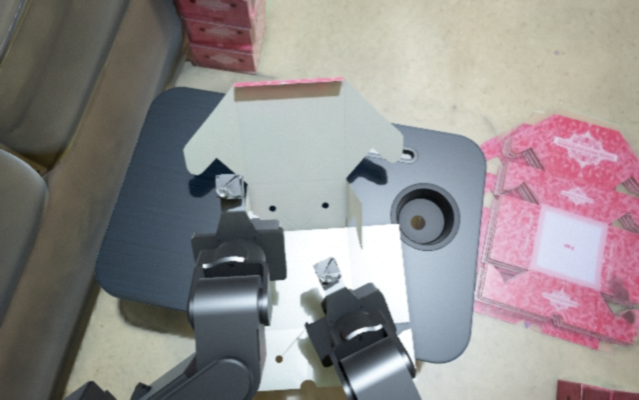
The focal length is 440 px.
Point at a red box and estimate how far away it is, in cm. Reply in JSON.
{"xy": [238, 43], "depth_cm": 92.8}
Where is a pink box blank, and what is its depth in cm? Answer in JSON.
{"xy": [575, 172], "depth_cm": 92.5}
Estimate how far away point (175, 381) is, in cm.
39.3
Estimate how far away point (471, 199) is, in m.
0.668
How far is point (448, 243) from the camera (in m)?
0.650
